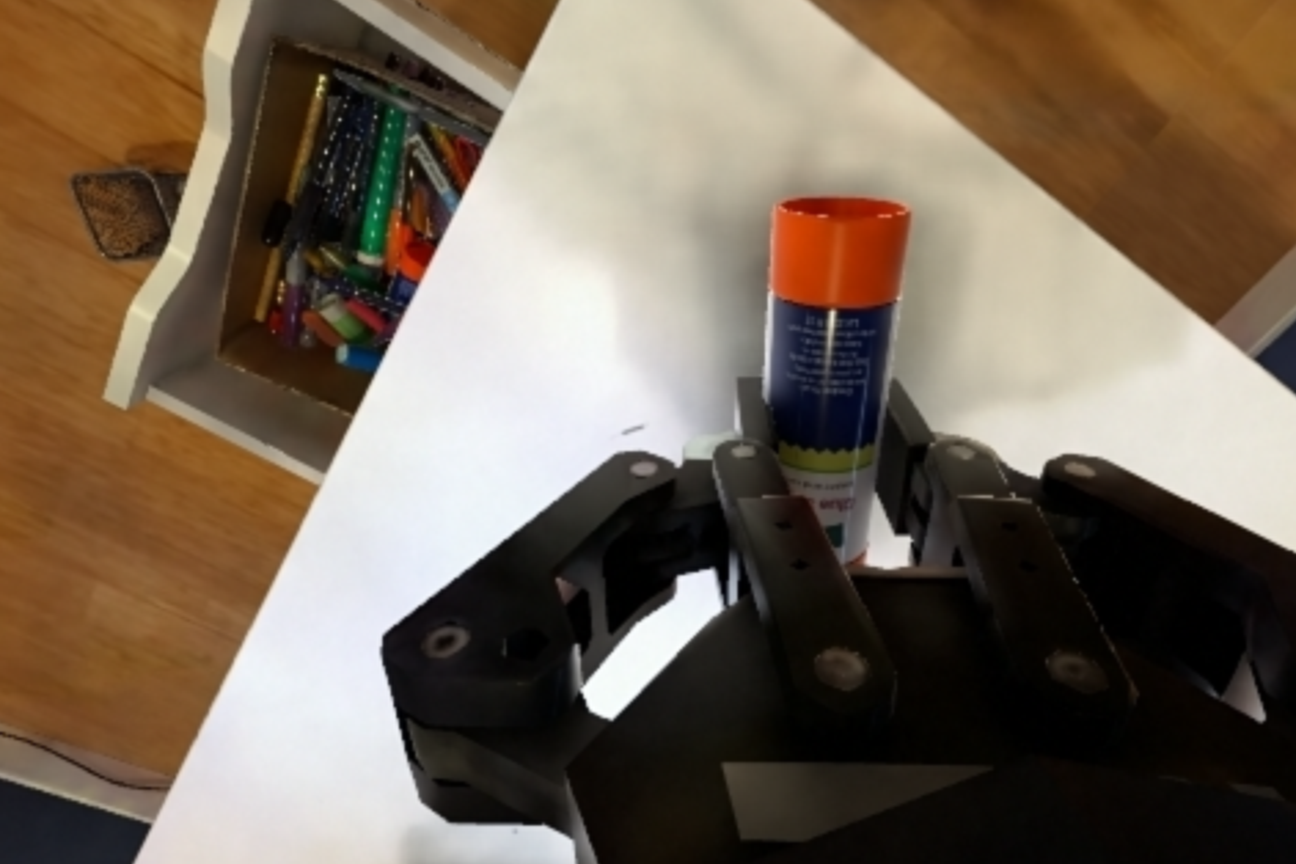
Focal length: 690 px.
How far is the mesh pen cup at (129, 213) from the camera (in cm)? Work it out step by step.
Real span ≈ 10.6 cm
Endpoints: (129, 168), (129, 261)
Span in pixels = 261 - 168 = 93 px
Depth = focal length * real span / span in pixels = 690 * 10.6 / 93 = 78.6 cm
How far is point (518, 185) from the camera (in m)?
0.158
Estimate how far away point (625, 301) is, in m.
0.169
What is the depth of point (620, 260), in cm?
16.5
